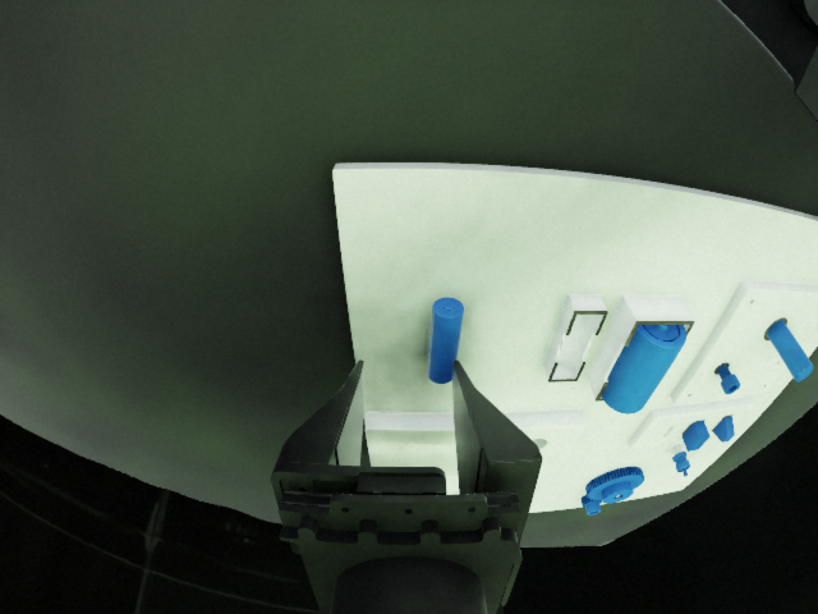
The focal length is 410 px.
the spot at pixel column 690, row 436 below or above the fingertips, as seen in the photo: Below
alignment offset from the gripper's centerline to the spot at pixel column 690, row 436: Right 23.4 cm, down 9.2 cm
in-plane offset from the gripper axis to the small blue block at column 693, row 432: Right 23.4 cm, down 8.7 cm
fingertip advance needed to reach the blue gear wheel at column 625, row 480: 7.2 cm
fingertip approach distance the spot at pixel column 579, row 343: 0.8 cm
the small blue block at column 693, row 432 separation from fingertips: 25.1 cm
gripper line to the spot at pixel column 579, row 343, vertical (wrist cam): Up 1.0 cm
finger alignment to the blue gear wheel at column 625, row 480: Right 21.2 cm, down 17.3 cm
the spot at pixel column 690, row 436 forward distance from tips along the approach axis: 3.2 cm
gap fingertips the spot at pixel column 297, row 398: 10.1 cm
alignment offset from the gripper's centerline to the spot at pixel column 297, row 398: Left 7.6 cm, down 4.9 cm
